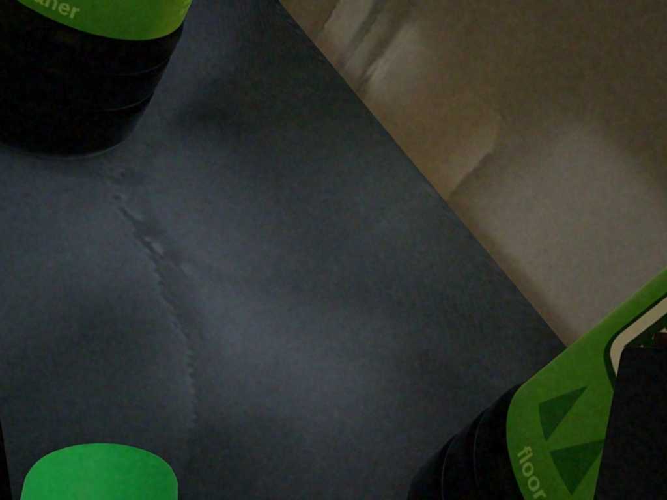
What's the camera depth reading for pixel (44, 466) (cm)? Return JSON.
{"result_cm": 14.2}
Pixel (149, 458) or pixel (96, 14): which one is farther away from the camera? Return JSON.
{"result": "pixel (96, 14)"}
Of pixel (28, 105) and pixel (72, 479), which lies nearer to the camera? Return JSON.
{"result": "pixel (72, 479)"}
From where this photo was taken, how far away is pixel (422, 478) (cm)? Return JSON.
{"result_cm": 21.6}
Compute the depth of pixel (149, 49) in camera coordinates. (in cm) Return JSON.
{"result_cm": 22.6}
